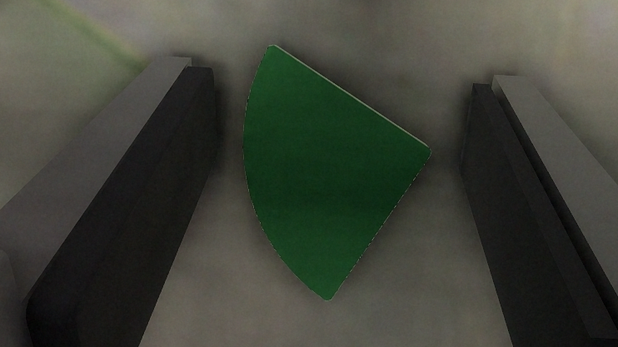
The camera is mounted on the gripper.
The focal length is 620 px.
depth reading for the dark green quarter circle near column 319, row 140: 3.1 in
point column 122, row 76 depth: 3.3 in
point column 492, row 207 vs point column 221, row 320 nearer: Point column 492, row 207
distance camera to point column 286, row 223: 3.2 in
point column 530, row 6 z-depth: 3.2 in
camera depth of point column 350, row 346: 3.5 in
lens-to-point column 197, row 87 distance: 2.8 in
